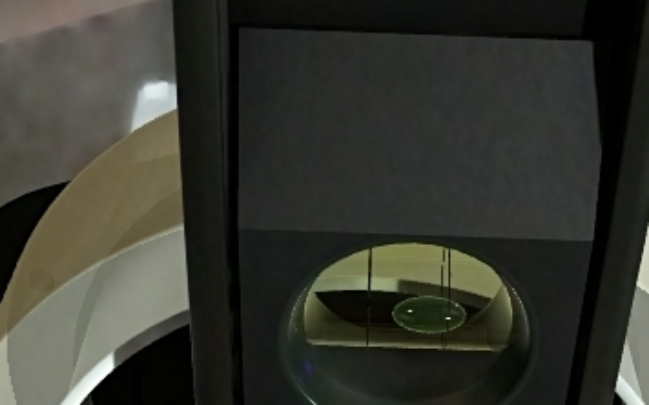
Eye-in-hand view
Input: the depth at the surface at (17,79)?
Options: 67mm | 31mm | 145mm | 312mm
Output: 145mm
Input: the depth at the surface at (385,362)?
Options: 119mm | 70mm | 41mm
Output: 119mm
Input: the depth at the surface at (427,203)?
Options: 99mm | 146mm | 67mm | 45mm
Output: 99mm
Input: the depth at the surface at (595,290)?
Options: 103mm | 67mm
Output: 103mm
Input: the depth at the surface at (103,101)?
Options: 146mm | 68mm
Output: 146mm
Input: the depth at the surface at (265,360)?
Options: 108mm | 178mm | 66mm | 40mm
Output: 108mm
